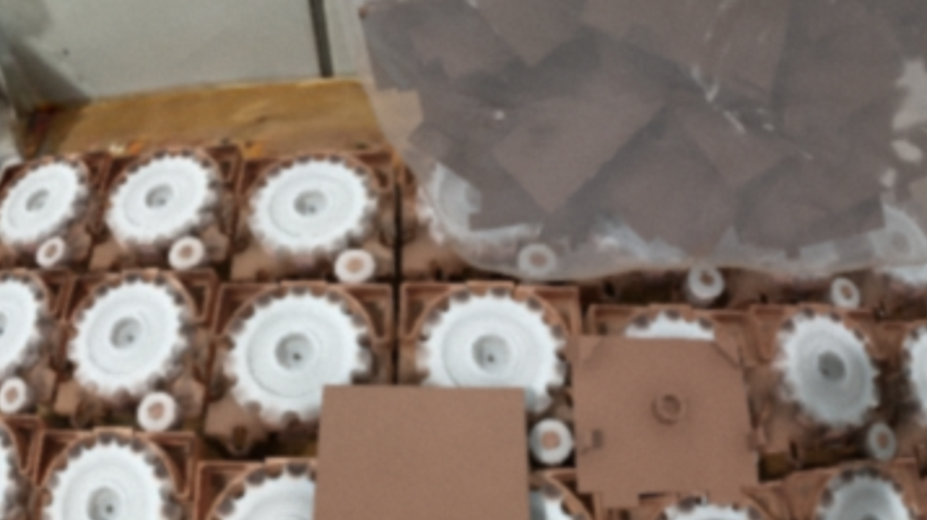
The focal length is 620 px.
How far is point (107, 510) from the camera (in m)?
0.173
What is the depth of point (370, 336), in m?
0.197
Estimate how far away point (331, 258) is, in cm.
20.8
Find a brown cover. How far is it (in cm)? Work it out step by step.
Location: (416, 487)
Opposite edges: (314, 478), (529, 482)
Size in the image = sqrt((529 - 314)^2 + (482 - 478)^2) = 215 px
Physical size: about 5.7 cm
Depth = focal length * physical size / size in the image = 620 * 5.7 / 215 = 16.4 cm
